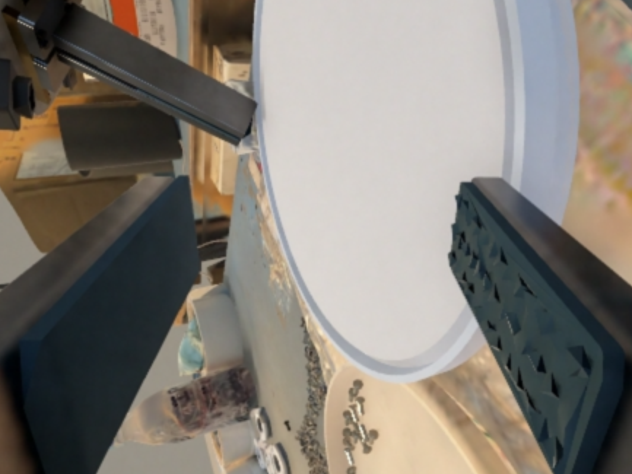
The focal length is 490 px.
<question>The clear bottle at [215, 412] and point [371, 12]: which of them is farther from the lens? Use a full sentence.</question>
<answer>When the clear bottle at [215, 412] and point [371, 12] are compared by camera distance, the farther is the clear bottle at [215, 412].</answer>
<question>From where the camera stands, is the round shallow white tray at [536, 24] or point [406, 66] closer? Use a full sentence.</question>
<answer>Of point [406, 66] and the round shallow white tray at [536, 24], the one nearer the lens is the round shallow white tray at [536, 24].</answer>
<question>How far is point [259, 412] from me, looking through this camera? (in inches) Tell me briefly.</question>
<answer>Point [259, 412] is at a depth of 20.0 in.</answer>
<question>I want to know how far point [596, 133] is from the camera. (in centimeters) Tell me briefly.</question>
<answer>The camera sees point [596, 133] at a depth of 11.3 cm.</answer>
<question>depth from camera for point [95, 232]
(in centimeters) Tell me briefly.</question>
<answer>In camera coordinates, point [95, 232] has a depth of 6.8 cm.</answer>
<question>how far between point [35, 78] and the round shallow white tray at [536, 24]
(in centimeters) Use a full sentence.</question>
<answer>The distance of point [35, 78] from the round shallow white tray at [536, 24] is about 23.5 cm.</answer>
